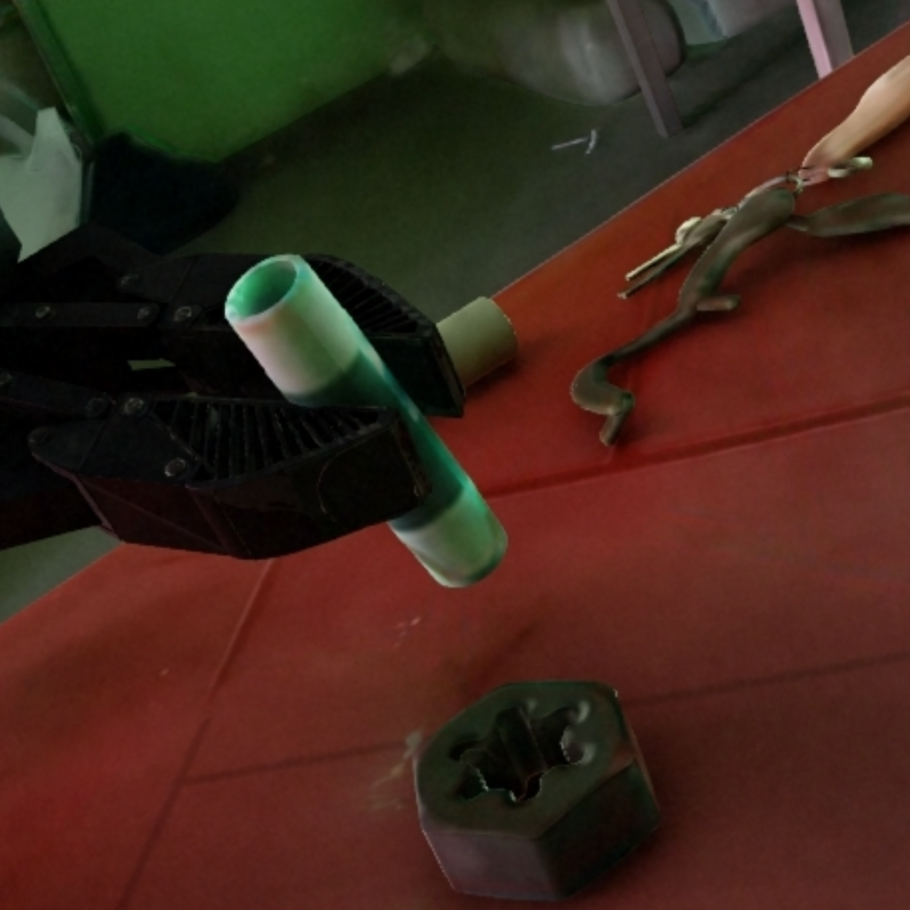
- Does the hexagonal threading die stretch wider than 10 cm? Write 1 for yes and 0 for no.
- 0
- What distance separates the hexagonal threading die from the camera, in centimeters? Use a full sentence.
- From the viewpoint of this photo, the hexagonal threading die is 39.2 cm away.
